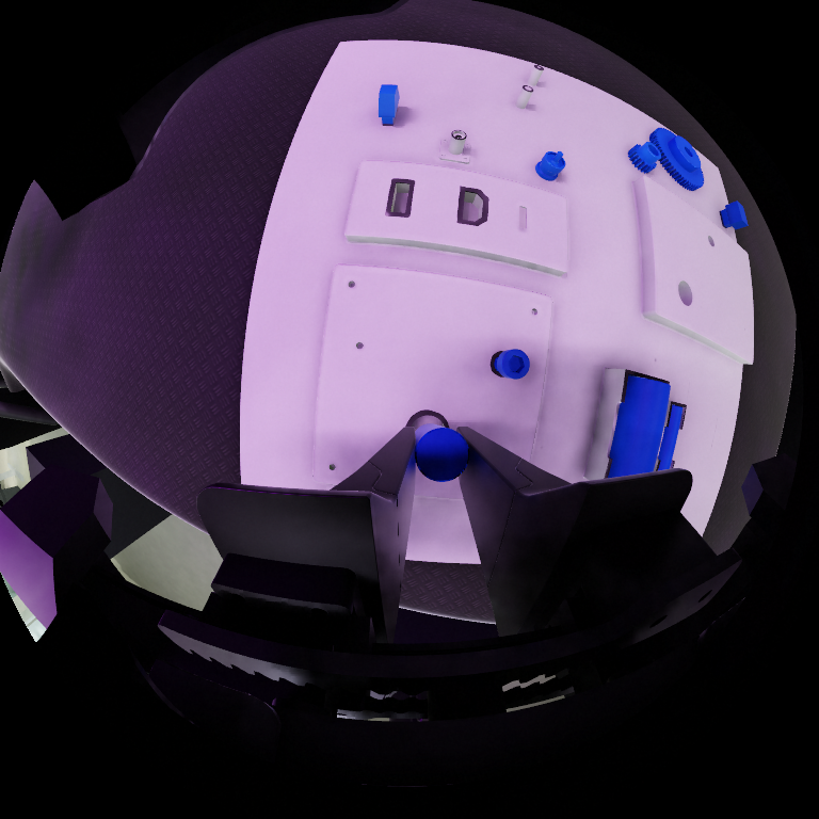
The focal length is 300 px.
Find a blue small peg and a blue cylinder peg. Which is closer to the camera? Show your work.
Blue small peg: pixel (511, 365), depth ≈ 12.7 cm
Blue cylinder peg: pixel (436, 443), depth ≈ 8.7 cm
Depths: 8.7 < 12.7
Closer to the camera: blue cylinder peg
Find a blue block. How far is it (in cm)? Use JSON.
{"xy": [387, 95], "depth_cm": 10.2}
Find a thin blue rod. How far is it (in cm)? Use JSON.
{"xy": [667, 443], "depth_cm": 14.4}
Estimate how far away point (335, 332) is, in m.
0.137
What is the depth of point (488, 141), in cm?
12.9
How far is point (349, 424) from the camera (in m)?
0.144
